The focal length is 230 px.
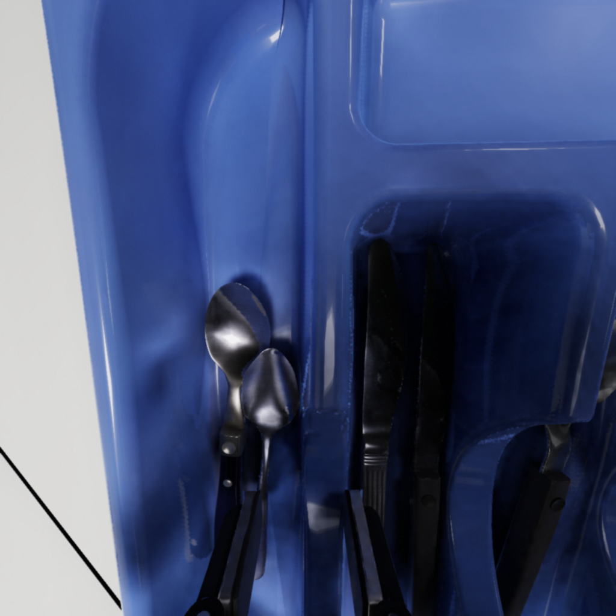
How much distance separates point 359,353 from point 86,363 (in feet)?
0.462

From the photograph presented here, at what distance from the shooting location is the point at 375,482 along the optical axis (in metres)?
0.110

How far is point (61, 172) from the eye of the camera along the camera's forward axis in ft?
0.357

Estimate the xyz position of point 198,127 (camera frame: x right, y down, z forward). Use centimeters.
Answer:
(-4.4, -7.2, 9.4)

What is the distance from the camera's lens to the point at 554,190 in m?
0.055

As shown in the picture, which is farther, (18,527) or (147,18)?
(18,527)

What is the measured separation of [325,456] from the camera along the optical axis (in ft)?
0.362

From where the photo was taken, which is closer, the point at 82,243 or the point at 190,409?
the point at 82,243

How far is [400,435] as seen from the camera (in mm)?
113

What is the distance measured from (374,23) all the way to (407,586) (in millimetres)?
260

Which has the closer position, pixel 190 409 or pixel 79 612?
pixel 190 409

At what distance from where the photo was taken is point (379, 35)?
0.291 ft

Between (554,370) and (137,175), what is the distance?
0.441 ft

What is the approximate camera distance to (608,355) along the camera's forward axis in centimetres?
9.4

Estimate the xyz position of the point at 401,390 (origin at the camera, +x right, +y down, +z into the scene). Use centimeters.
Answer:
(4.4, 3.8, 10.9)

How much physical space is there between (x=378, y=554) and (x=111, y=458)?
0.316ft

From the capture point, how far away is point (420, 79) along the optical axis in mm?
91
